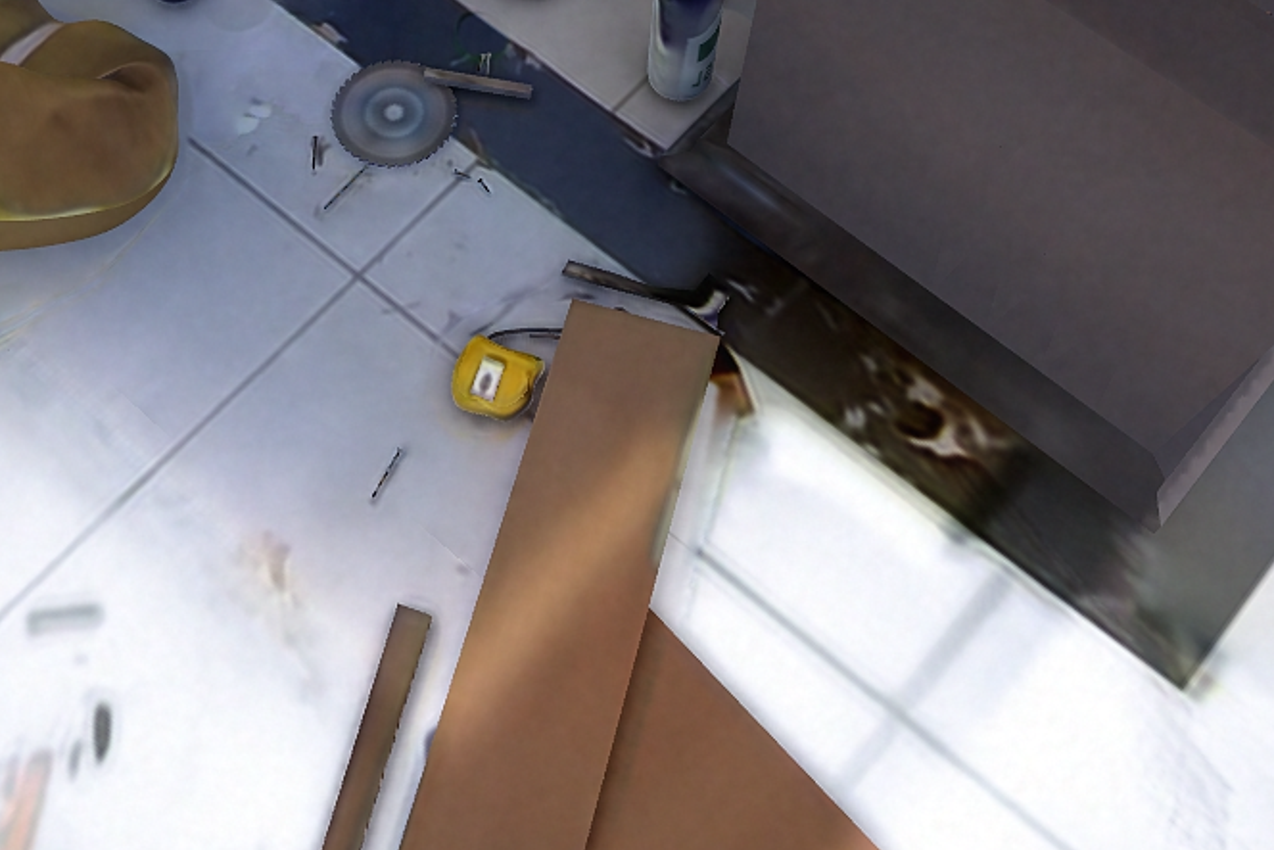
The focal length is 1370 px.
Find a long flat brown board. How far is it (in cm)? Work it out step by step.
Position in the image: (616, 392)
Opposite edges: (458, 657), (621, 708)
Size in the image = sqrt((621 - 458)**2 + (708 - 657)**2) = 171 px
Physical size ~ 13.4 cm
Depth = focal length * physical size / size in the image = 1370 * 13.4 / 171 = 107.4 cm
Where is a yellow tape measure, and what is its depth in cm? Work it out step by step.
Position in the image: (474, 378)
Opposite edges: (464, 348), (537, 380)
Size in the image = sqrt((537 - 464)**2 + (380 - 348)**2) = 80 px
Physical size ~ 6.9 cm
Depth = focal length * physical size / size in the image = 1370 * 6.9 / 80 = 118.2 cm
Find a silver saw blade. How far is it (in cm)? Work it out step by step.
Position in the image: (375, 98)
Opposite edges: (345, 149), (435, 82)
Size in the image = sqrt((435 - 345)**2 + (149 - 82)**2) = 112 px
Physical size ~ 11.0 cm
Depth = focal length * physical size / size in the image = 1370 * 11.0 / 112 = 134.6 cm
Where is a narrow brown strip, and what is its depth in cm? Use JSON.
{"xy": [403, 661], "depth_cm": 111.1}
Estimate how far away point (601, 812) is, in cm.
107.0
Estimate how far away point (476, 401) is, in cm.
117.5
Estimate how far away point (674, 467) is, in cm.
114.1
